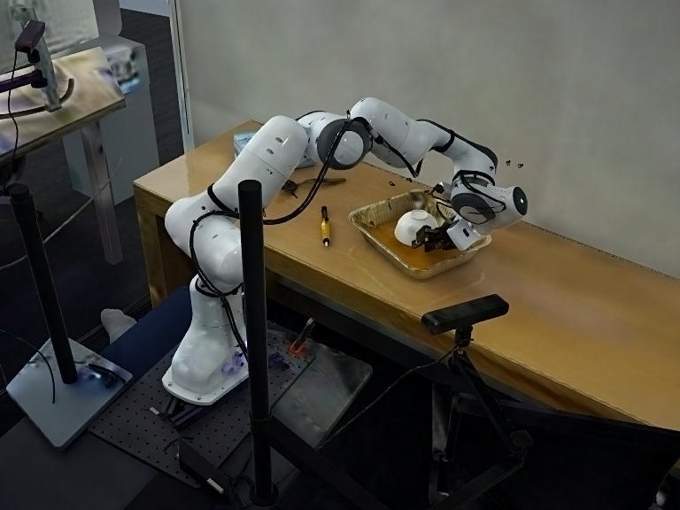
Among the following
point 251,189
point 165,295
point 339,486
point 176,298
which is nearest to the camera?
point 251,189

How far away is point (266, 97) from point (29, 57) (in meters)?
0.868

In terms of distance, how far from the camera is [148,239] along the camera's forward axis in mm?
2478

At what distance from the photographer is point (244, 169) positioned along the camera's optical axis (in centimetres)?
155.8

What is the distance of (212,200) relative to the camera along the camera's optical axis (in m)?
1.584

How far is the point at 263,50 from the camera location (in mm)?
2569

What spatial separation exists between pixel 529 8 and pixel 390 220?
0.668m

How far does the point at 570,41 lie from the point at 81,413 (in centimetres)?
144.7

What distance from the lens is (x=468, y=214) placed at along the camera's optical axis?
181.2 cm

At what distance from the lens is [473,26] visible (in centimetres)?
207.0

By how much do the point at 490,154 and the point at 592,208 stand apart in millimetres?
445

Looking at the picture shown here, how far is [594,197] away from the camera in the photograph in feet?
6.866

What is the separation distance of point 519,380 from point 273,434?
66.5cm

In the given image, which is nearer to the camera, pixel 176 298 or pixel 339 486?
pixel 339 486

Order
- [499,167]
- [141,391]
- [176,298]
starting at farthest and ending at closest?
1. [499,167]
2. [176,298]
3. [141,391]

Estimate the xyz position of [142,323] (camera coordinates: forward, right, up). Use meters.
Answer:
(1.959, -0.497, -0.172)

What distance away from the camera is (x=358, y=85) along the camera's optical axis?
239.9 cm

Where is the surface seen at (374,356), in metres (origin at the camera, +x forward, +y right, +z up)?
(2.933, 0.128, -0.381)

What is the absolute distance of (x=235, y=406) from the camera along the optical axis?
5.672ft

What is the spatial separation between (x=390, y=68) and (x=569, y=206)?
65.7 centimetres

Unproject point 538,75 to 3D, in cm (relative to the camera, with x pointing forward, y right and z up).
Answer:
(202.4, 51.6, 46.5)

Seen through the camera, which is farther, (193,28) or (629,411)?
(193,28)

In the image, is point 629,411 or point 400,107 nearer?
point 629,411
